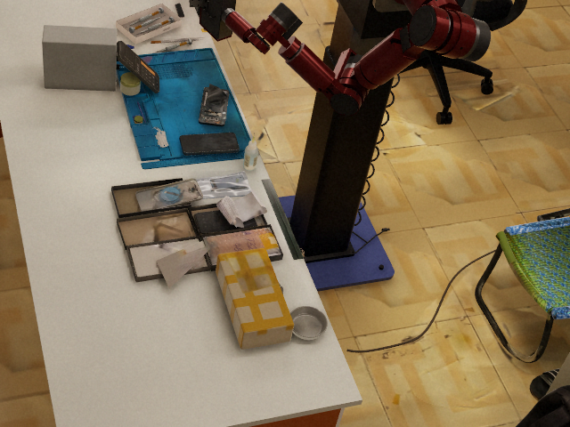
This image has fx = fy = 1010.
Prompt: Depth-wise, how much farther is the spot at pixel (203, 111) than the yellow-taped box seen at (264, 307)?
Options: 0.50 m | 1.04 m | 0.24 m | 2.18 m
Response: 0.50 m

Prompt: Depth-wise, how much farther is the blue silicone work mat seen at (195, 64) than the spot at pixel (165, 266)?
Options: 0.13 m | 1.15 m | 0.55 m | 0.26 m
Response: 0.55 m

Prompt: Depth-wise, how much farther is the spot at pixel (119, 12) than the display box seen at (147, 226)?
Options: 0.35 m | 0.57 m
Response: 0.57 m

Prompt: What distance separates the black-rimmed box seen at (272, 258) from the camera?
Options: 1.63 m | 3.47 m | 2.38 m
Response: 2.38 m

Prompt: Distance from camera to the spot at pixel (38, 183): does it exceed 1 m?
Options: No | Yes
Response: Yes

